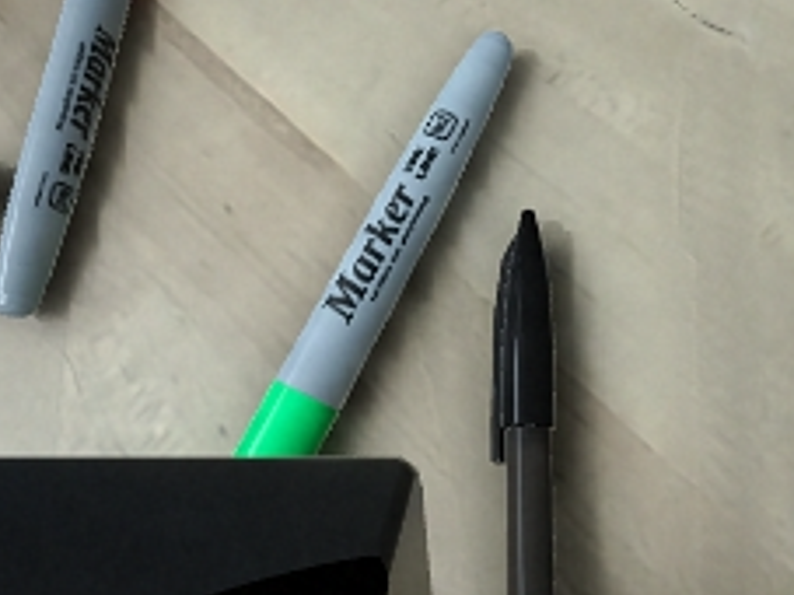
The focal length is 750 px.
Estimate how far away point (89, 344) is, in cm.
16.3
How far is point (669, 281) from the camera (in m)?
0.15
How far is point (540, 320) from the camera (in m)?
0.14
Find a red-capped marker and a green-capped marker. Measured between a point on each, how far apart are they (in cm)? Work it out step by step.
Red-capped marker: at (85, 71), depth ≈ 17.7 cm
Green-capped marker: at (365, 281), depth ≈ 14.4 cm
Gap across the image ≈ 8.7 cm
Depth gap = 17.7 - 14.4 = 3.3 cm
Distance = √(gap across the image² + depth gap²) = √(8.7² + 3.3²) = 9.3 cm
